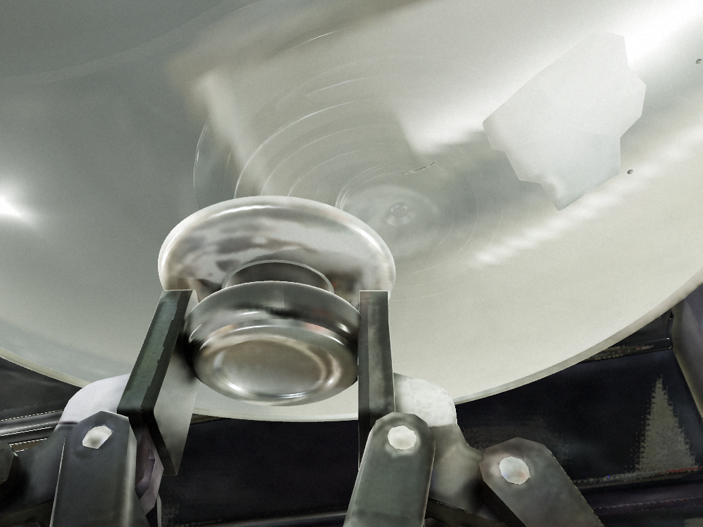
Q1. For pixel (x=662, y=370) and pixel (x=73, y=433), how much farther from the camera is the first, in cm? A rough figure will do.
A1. By about 26 cm.

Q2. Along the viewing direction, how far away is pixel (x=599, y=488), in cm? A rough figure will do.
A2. Its depth is about 34 cm.

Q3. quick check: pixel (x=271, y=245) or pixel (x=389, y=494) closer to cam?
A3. Pixel (x=389, y=494), it seems.

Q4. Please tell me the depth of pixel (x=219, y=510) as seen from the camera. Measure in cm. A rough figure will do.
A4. Roughly 40 cm.

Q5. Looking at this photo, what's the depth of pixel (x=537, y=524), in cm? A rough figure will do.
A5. 9 cm from the camera.

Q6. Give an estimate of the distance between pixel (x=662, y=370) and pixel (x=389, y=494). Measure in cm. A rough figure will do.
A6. About 33 cm apart.

